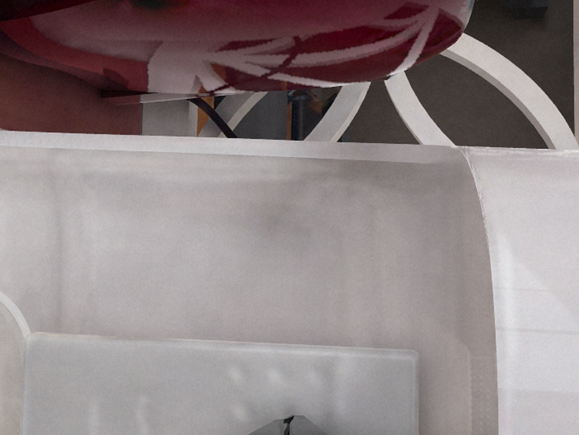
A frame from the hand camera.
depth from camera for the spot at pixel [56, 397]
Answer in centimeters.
17.6cm
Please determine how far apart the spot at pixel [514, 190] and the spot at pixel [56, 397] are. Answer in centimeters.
13.1cm
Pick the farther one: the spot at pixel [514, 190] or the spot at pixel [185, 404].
The spot at pixel [185, 404]
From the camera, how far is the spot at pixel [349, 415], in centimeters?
15.9cm
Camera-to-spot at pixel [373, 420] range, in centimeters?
15.7cm
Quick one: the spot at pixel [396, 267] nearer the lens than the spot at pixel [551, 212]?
No
